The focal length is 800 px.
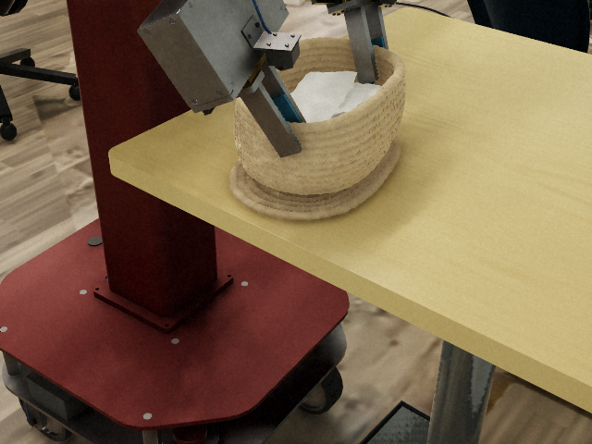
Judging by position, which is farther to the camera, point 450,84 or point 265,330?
point 265,330

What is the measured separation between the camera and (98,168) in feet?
3.94

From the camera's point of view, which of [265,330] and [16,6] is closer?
[265,330]

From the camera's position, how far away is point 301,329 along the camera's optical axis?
128.7cm

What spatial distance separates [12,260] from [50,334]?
2.440 ft

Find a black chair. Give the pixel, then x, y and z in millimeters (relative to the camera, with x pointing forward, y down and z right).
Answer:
(27, 71), at (2575, -482, -861)

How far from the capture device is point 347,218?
77.3 centimetres

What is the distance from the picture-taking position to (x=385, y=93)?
0.78m

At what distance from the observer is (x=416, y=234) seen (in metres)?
0.75

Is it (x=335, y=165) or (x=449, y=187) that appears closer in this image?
(x=335, y=165)

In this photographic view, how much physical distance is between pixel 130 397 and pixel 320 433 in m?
0.48

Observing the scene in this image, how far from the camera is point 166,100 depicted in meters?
1.10

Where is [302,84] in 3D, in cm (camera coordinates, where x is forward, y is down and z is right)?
(86.0, -14.7, 0.7)

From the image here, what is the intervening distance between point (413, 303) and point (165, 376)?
622mm

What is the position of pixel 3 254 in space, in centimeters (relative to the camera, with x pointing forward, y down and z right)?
(196.4, 8.0, -71.6)

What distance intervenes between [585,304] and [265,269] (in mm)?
802

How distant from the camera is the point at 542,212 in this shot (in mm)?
787

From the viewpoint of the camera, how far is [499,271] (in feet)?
2.32
